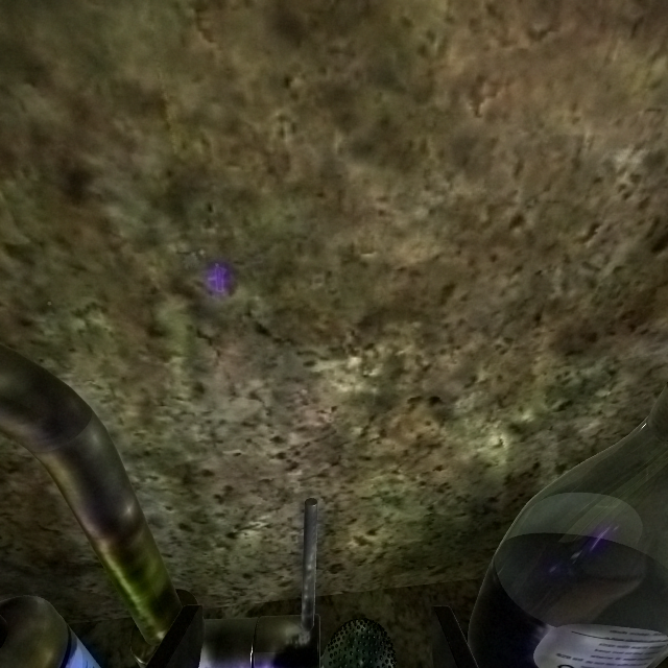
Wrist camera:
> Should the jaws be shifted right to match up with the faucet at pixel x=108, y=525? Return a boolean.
false
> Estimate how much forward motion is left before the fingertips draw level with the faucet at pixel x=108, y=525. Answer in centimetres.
0.6 centimetres
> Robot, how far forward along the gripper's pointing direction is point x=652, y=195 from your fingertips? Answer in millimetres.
9 millimetres
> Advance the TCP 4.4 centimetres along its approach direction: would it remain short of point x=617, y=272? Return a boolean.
false
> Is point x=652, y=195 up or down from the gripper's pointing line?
up
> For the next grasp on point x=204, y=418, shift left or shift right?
left
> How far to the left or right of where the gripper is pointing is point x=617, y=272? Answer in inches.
right 6.2 inches
